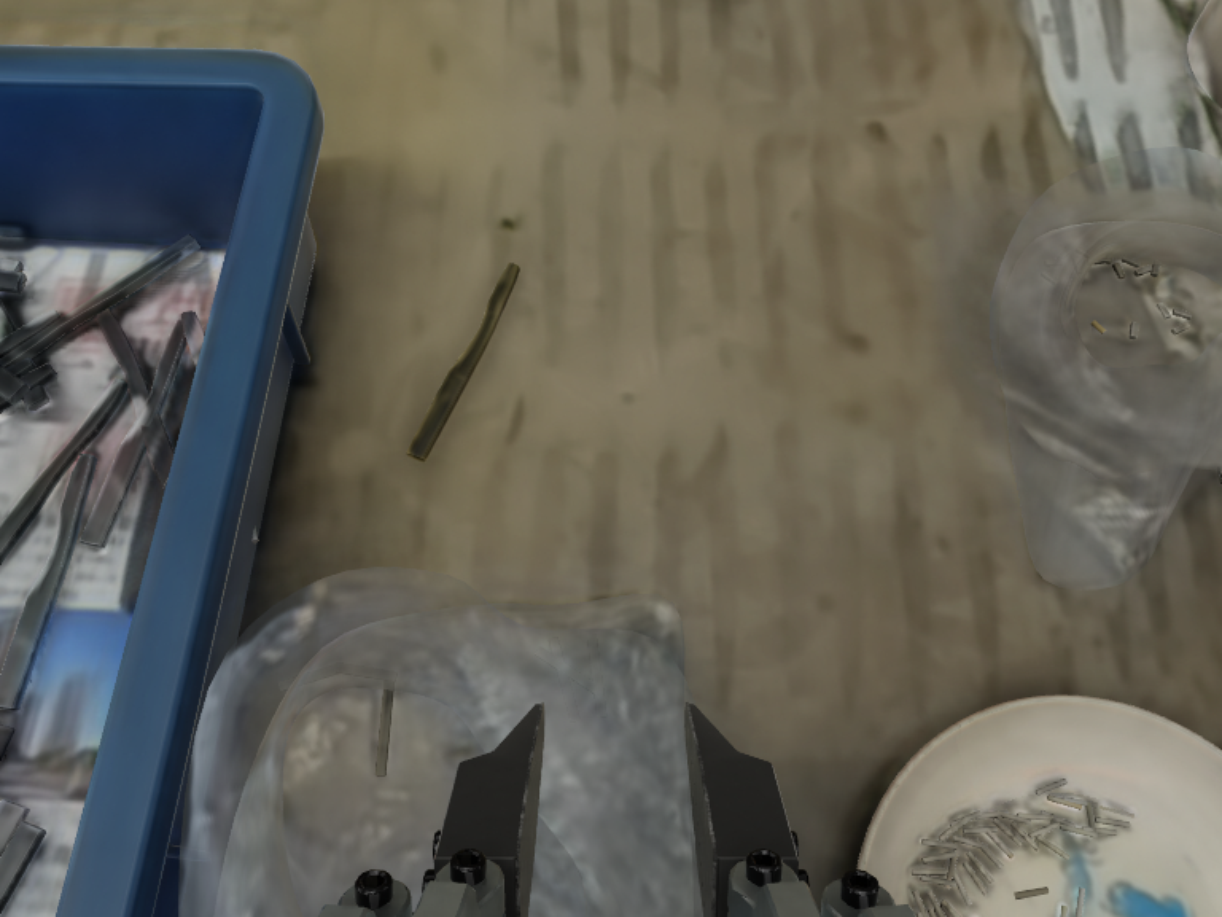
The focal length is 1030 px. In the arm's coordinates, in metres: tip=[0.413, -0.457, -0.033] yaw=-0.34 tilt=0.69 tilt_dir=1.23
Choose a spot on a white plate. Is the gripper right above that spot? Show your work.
White plate: at (1097, 752)
Spot straight below the gripper: (612, 751)
Offset right in the picture: about 0.133 m
Offset up in the picture: about 0.002 m
Picture right, in the arm's axes = (cos(yaw), sin(yaw)) = (cos(-0.34), sin(-0.34)) = (0.943, -0.333)
Picture up, in the arm's axes = (-sin(yaw), cos(yaw)) = (0.333, 0.943)
Move = offset right * picture right + offset up * picture up = 0.133 * (0.943, -0.333) + 0.002 * (0.333, 0.943) = (0.126, -0.042) m
Goal = tip + move = (0.413, -0.457) + (0.126, -0.042) = (0.539, -0.499) m
Distance to move = sqrt(0.126^2 + (-0.042)^2) = 0.133 m
Lined up (within 0.02 m)? 0.133 >= 0.02, so no
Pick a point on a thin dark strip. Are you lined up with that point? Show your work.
Thin dark strip: at (468, 363)
Spot straight below the gripper: (612, 751)
Offset right in the picture: about -0.048 m
Offset up in the picture: about 0.126 m
Picture right, in the arm's axes = (cos(yaw), sin(yaw)) = (cos(-0.34), sin(-0.34)) = (0.943, -0.333)
Picture up, in the arm's axes = (-sin(yaw), cos(yaw)) = (0.333, 0.943)
Move = offset right * picture right + offset up * picture up = -0.048 * (0.943, -0.333) + 0.126 * (0.333, 0.943) = (-0.003, 0.135) m
Goal = tip + move = (0.413, -0.457) + (-0.003, 0.135) = (0.410, -0.322) m
Distance to move = sqrt((-0.003)^2 + 0.135^2) = 0.135 m
Lined up (within 0.02 m)? 0.135 >= 0.02, so no
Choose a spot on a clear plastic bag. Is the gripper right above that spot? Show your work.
Clear plastic bag: at (1111, 417)
Spot straight below the gripper: (612, 751)
Offset right in the picture: about 0.145 m
Offset up in the picture: about 0.094 m
Picture right, in the arm's axes = (cos(yaw), sin(yaw)) = (cos(-0.34), sin(-0.34)) = (0.943, -0.333)
Picture up, in the arm's axes = (-sin(yaw), cos(yaw)) = (0.333, 0.943)
Move = offset right * picture right + offset up * picture up = 0.145 * (0.943, -0.333) + 0.094 * (0.333, 0.943) = (0.168, 0.040) m
Goal = tip + move = (0.413, -0.457) + (0.168, 0.040) = (0.581, -0.417) m
Distance to move = sqrt(0.168^2 + 0.040^2) = 0.173 m
Lined up (within 0.02 m)? 0.173 >= 0.02, so no
